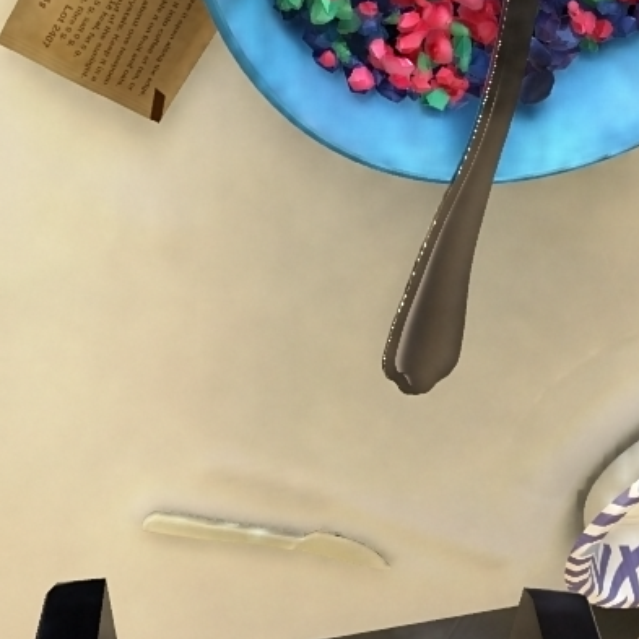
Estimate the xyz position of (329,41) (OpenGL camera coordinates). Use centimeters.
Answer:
(0.2, 6.2, -22.2)

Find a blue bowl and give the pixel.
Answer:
(234, 5)

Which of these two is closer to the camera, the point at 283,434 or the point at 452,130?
the point at 452,130

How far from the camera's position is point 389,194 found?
0.33 meters

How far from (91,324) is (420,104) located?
0.14 metres

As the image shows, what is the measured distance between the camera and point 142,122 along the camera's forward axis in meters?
0.28

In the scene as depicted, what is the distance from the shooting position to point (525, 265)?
375 millimetres

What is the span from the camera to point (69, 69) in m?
0.26

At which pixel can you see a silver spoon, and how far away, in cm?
(420,352), 25.9 cm

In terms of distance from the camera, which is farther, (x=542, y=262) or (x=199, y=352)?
(x=542, y=262)

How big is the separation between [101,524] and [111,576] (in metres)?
0.04

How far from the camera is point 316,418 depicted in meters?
0.40

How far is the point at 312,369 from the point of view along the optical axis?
1.239 ft

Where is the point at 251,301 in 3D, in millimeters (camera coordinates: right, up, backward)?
(-24, 6, -341)

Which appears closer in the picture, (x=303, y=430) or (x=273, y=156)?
(x=273, y=156)

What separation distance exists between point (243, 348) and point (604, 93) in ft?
0.52

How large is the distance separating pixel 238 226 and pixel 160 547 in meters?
0.17

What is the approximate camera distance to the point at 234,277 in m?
0.33

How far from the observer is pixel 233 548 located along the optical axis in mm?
447
